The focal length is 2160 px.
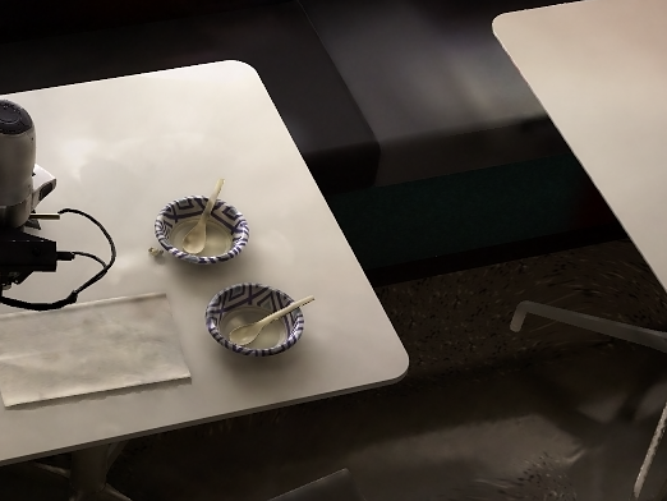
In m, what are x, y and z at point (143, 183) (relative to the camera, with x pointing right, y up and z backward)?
(-0.310, 0.109, -3.509)

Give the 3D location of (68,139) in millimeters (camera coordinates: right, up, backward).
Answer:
(-439, 183, -3558)

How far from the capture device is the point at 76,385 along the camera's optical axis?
10.445ft

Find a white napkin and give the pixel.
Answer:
(67, 335)

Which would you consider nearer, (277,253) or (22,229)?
(22,229)

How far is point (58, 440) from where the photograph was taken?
3.109 m

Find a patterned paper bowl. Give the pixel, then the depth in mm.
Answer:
(189, 210), 3449 mm

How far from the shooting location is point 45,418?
3.134 meters

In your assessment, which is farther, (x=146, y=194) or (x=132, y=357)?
(x=146, y=194)

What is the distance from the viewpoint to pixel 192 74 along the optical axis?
3715mm

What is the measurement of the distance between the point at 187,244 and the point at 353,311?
11.28 inches

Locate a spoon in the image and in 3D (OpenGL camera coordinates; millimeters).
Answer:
(244, 339), at (-136, -136, -3290)

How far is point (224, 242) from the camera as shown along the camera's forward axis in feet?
11.274

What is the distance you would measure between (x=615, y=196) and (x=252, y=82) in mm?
651

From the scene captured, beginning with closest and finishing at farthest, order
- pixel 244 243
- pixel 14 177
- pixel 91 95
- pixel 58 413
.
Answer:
pixel 14 177, pixel 58 413, pixel 244 243, pixel 91 95

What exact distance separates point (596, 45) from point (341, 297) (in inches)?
32.50

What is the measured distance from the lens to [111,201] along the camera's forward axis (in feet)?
11.382

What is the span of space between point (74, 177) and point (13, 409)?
50.5cm

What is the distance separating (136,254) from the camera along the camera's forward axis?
11.128ft

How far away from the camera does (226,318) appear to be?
3.317m
